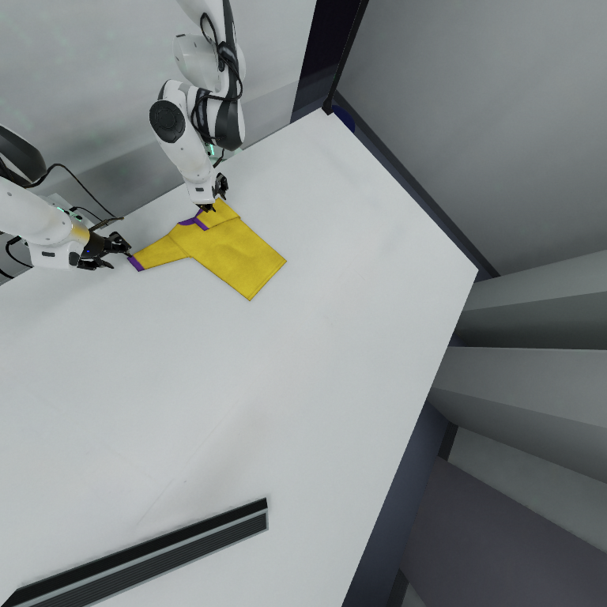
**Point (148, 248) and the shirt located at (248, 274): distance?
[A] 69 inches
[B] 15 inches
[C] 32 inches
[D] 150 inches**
B

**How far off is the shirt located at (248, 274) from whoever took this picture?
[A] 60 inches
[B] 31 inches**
B

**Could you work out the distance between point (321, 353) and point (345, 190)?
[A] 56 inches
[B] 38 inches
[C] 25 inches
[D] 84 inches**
B

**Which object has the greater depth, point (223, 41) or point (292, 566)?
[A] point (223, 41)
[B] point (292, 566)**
B

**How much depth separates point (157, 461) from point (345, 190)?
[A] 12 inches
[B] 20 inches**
B

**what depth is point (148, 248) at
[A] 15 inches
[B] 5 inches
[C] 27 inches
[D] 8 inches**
C

